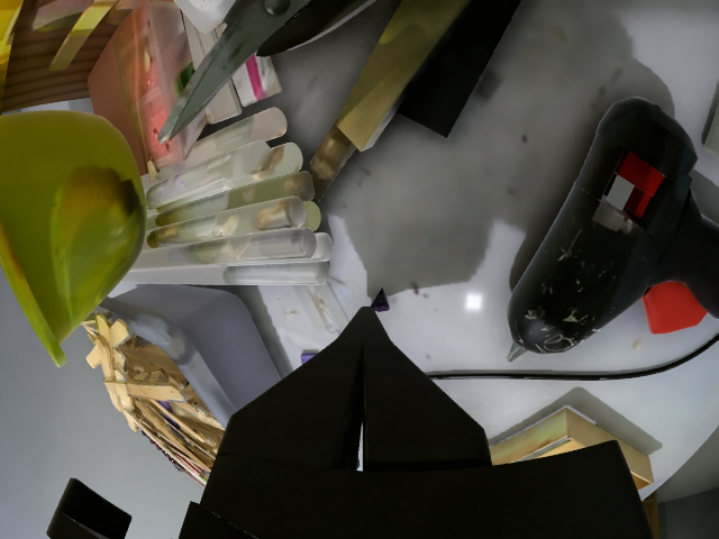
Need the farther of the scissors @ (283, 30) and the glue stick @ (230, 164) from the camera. glue stick
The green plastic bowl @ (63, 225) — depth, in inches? 2.9
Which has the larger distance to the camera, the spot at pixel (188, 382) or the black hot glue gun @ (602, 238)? spot at pixel (188, 382)
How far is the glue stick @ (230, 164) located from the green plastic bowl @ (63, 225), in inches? 2.6
